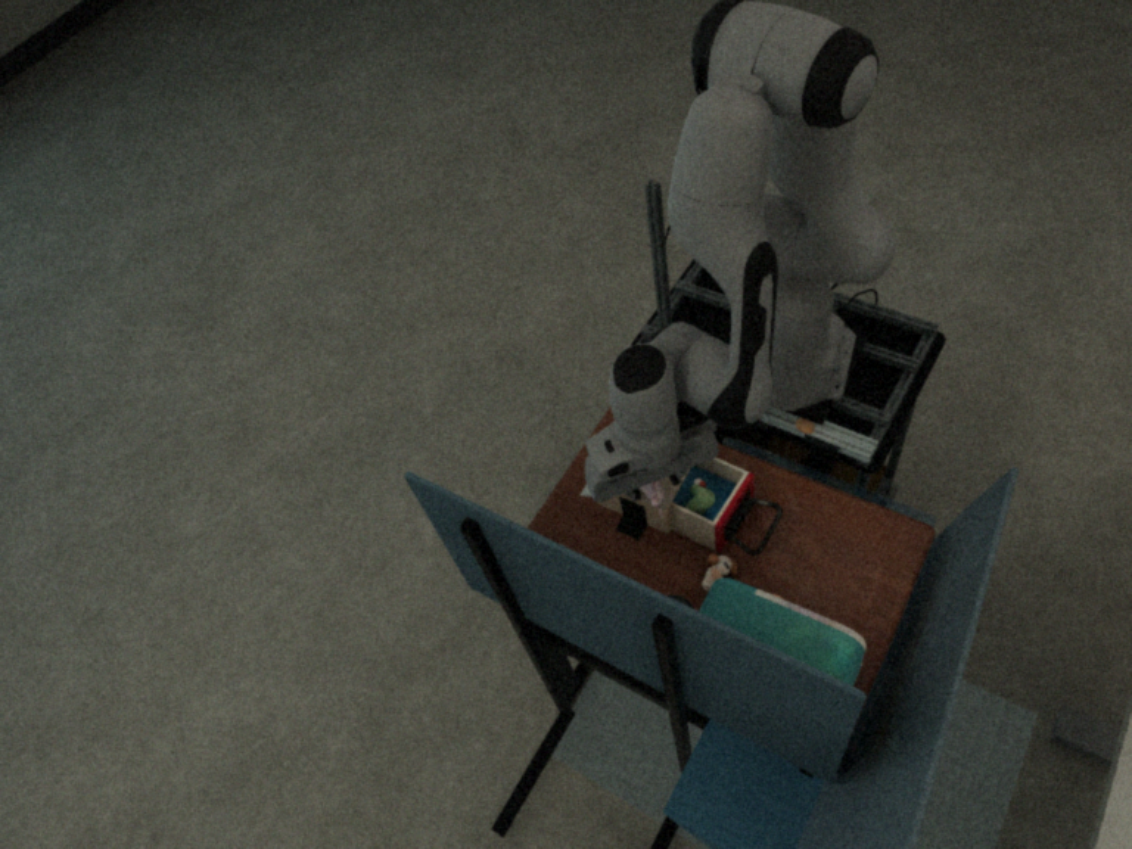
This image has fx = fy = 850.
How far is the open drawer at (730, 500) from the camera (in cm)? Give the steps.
Real span ≈ 13.7 cm
Edge pixels: (707, 547), (745, 471)
Apparent span = √((745 - 707)² + (547 - 471)²) = 85 px
Distance = focal length × real span / apparent span = 850 × 13.7 / 85 = 137.0 cm
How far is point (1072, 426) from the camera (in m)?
2.127
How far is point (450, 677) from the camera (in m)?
2.008
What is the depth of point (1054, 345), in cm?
227.4
